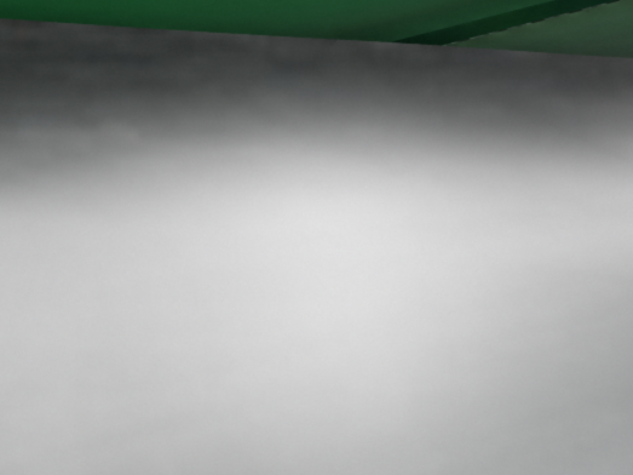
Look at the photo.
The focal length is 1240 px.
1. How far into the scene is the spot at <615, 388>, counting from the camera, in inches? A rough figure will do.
Depth: 5 in.
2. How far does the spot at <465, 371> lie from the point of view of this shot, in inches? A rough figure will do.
That's 5 in.
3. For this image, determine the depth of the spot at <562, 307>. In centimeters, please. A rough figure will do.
Looks like 13 cm.
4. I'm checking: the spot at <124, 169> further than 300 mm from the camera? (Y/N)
N
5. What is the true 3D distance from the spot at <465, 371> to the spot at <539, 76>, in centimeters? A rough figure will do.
It comes to 4 cm.
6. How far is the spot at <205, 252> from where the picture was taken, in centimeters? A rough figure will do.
14 cm from the camera.
